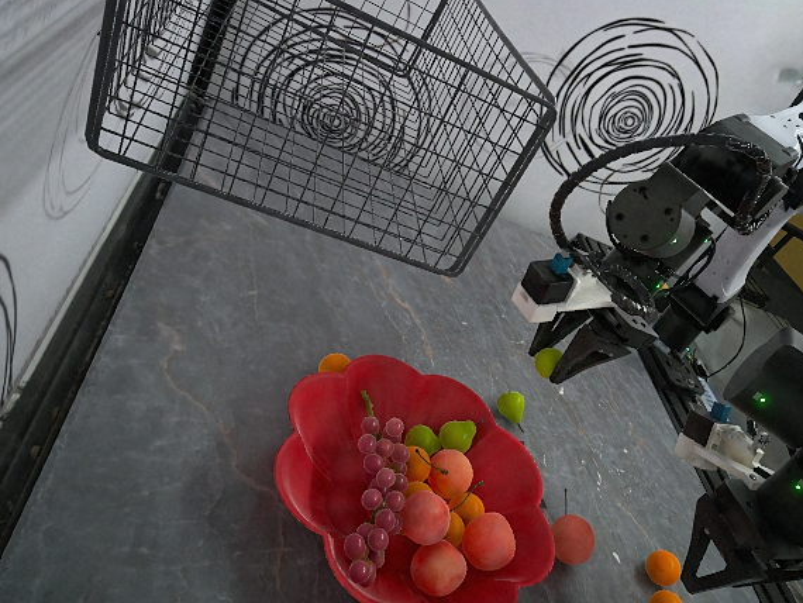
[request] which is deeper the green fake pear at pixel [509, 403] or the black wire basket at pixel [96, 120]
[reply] the green fake pear
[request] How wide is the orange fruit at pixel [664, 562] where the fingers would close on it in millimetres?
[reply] 33 mm
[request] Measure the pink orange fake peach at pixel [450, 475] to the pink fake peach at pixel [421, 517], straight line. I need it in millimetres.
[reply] 80 mm
